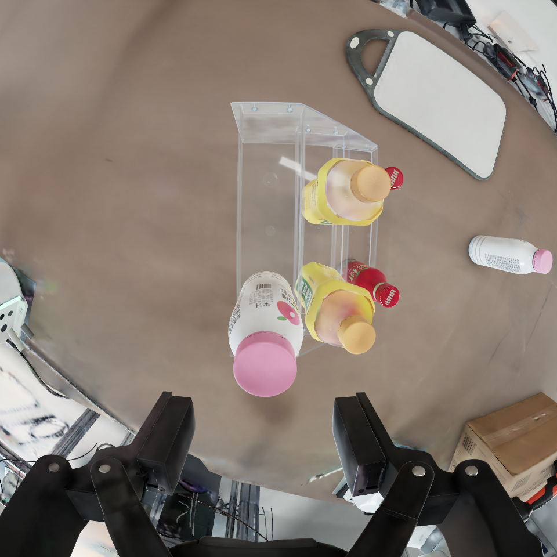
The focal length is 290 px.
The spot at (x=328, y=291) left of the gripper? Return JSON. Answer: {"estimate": false}
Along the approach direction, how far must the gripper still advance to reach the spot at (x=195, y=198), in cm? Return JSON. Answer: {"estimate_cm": 38.2}
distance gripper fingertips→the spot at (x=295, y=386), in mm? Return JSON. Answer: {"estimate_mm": 450}
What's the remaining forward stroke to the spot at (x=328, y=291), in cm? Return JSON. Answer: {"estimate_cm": 13.3}
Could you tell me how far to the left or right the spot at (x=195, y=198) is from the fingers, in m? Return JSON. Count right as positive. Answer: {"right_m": -0.127}
